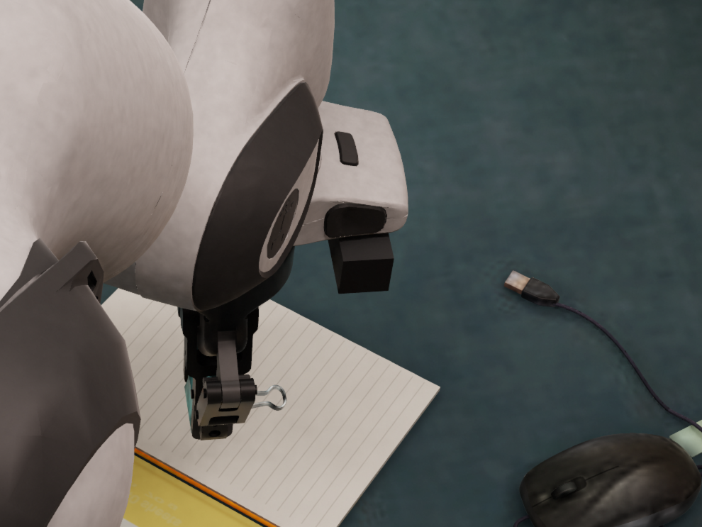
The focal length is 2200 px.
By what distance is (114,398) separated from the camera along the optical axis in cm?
54.8

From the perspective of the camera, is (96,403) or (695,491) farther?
(695,491)

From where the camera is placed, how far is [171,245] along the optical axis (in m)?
0.907

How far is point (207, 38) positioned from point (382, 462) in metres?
0.440

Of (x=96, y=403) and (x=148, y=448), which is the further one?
(x=148, y=448)

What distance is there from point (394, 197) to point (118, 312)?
33.9 cm

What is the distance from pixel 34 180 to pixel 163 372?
735mm

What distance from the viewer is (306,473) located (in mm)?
1289

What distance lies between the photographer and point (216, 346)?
3.623 feet

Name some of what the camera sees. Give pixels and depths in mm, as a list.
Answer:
- black computer mouse [664,474]: 1279 mm

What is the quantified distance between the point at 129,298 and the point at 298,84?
1.415ft

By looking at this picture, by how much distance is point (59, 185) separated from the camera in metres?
0.606

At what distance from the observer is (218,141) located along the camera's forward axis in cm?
90.8

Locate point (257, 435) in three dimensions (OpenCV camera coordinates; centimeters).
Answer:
(-5.6, 10.2, 130.2)

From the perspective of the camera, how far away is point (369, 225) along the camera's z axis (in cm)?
106.5

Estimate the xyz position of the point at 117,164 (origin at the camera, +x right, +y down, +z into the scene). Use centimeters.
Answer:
(-6.7, -2.9, 63.4)

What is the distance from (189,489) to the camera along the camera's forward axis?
4.188 feet

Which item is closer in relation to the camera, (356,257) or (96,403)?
(96,403)
